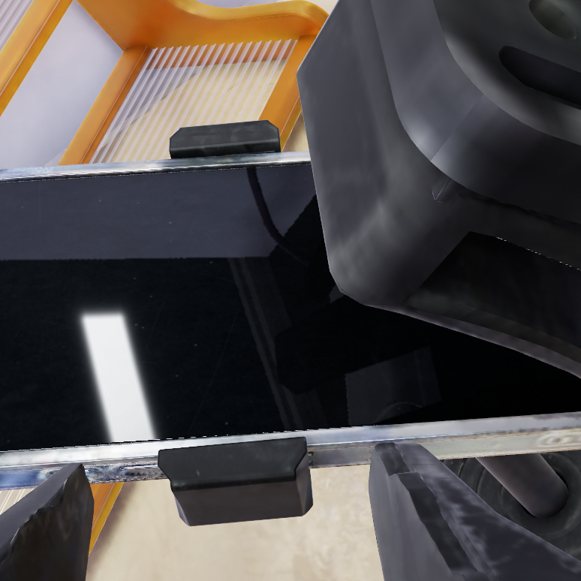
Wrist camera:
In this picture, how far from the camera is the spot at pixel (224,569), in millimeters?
419

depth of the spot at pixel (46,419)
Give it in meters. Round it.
0.17

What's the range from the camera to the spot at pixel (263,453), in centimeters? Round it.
16

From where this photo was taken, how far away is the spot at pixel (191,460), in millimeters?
158

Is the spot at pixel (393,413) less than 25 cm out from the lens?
Yes.

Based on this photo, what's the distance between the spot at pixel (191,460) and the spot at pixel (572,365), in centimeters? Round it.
10

